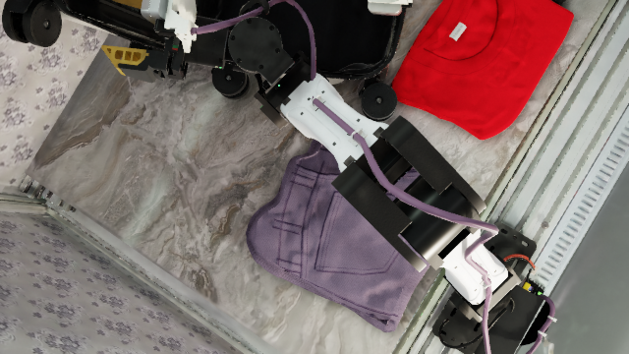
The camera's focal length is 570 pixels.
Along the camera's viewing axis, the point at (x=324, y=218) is 0.903 metres out.
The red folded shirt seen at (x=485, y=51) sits 0.903 metres from the camera.
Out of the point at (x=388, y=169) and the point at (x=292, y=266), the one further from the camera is the point at (x=292, y=266).
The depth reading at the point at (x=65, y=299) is 0.791 metres.
